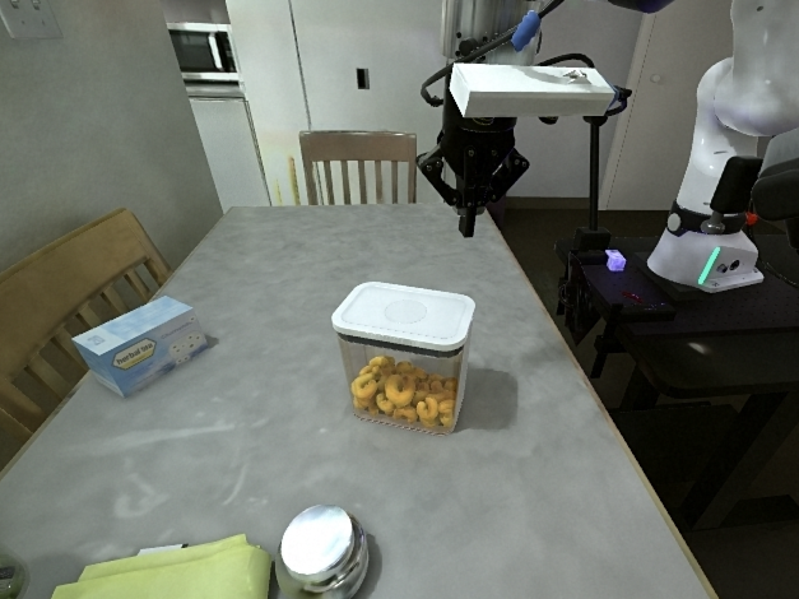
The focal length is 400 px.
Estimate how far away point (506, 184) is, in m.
0.446
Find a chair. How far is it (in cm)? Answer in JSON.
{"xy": [385, 147], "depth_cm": 148.4}
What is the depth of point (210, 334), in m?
0.682
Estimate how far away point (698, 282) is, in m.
0.783
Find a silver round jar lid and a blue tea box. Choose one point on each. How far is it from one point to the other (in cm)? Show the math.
Silver round jar lid: pixel (302, 549), depth ≈ 34.9 cm
Blue tea box: pixel (168, 321), depth ≈ 58.1 cm
Difference across the image ≈ 34.2 cm
Depth difference = 58.1 − 34.9 = 23.2 cm
Distance = √(difference across the image² + depth difference²) = √(34.2² + 23.2²) = 41.3 cm
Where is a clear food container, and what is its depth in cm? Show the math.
Pixel: (404, 386)
Opposite edges: (347, 385), (466, 378)
Span in pixels = √((466 − 347)² + (385 − 378)²) = 119 px
Physical span ≈ 15.1 cm
Distance = focal length × physical span / span in pixels = 400 × 15.1 / 119 = 50.8 cm
